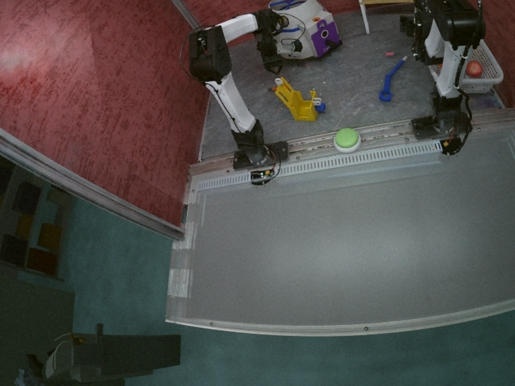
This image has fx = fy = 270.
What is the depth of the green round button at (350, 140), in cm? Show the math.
Real size ≈ 8.5 cm
Opposite edges: (333, 140), (361, 140)
Size in the image = 361 - 333 = 28 px
Depth = focal length × real size / size in the image = 270 × 8.5 / 28 = 82.0 cm
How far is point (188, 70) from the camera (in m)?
1.091
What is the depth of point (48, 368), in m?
0.927
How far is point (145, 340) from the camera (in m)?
1.302
